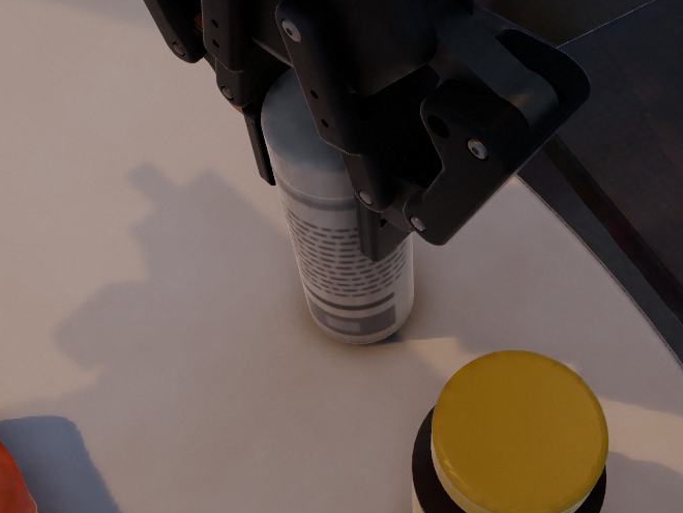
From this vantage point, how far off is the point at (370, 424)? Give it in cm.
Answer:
Its depth is about 32.4 centimetres.
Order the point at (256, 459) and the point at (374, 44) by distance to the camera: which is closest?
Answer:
The point at (374, 44).
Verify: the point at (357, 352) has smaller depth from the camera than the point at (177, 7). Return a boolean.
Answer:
false
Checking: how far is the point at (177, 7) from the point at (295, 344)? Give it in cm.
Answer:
Straight line: 14.3 centimetres.
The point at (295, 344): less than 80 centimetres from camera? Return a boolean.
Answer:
true
